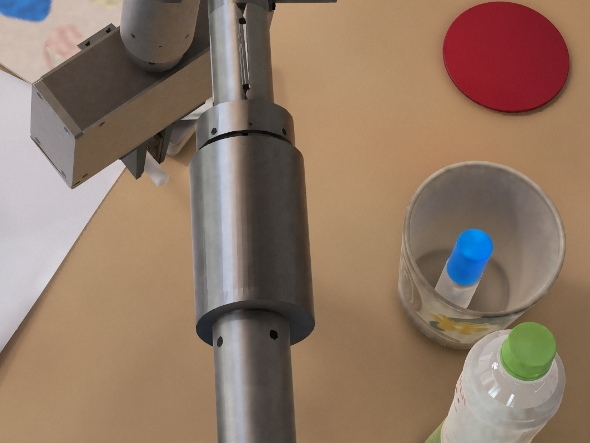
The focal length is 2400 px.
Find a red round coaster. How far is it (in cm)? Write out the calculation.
Pixel: (512, 60)
Edges: (448, 28), (563, 85)
Size in pixels = √((563 - 448)² + (85 - 28)²) = 128 px
Actual size ≈ 9.3 cm
Depth = focal length · actual size / size in pixels = 2400 · 9.3 / 128 = 174.4 cm
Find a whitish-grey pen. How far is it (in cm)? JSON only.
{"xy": [151, 168], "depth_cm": 157.1}
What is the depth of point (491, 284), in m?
1.65
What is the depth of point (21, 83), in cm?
168.9
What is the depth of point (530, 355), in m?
1.42
